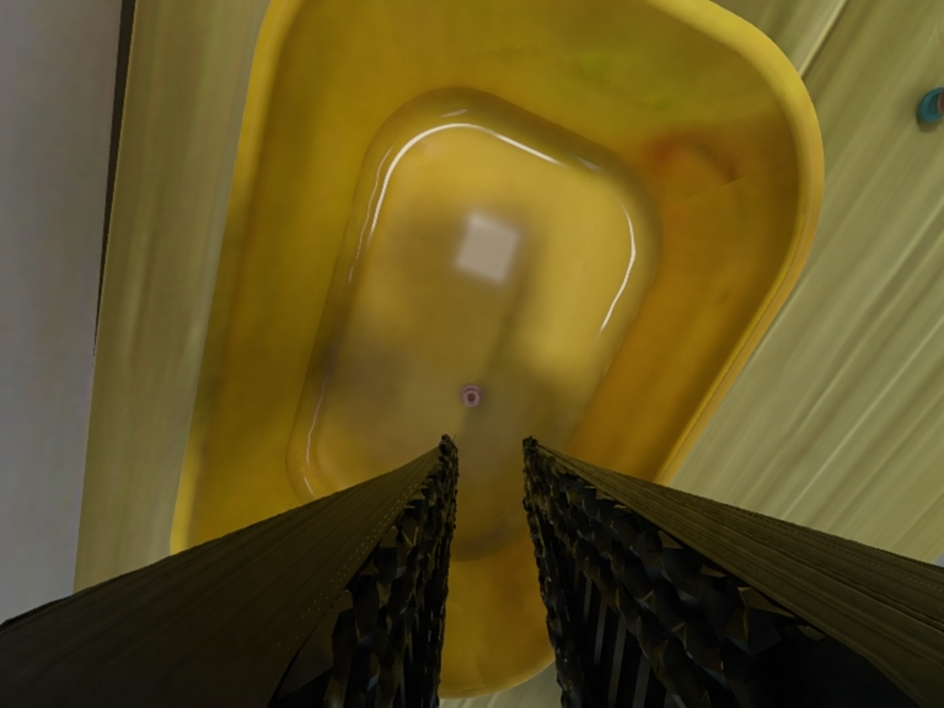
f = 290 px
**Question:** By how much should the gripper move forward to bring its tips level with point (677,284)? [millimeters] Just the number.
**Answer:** 30

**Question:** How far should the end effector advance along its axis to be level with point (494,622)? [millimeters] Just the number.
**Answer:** 16

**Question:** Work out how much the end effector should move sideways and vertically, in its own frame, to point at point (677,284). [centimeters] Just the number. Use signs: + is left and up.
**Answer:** [-7.1, 5.4]

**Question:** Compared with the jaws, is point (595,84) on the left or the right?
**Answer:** right

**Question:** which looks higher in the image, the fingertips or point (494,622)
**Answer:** the fingertips

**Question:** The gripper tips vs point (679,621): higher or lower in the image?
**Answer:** higher

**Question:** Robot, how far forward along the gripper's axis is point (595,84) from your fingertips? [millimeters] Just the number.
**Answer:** 19

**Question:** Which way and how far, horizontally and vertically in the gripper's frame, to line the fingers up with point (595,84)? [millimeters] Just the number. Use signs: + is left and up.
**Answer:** [-31, 110]

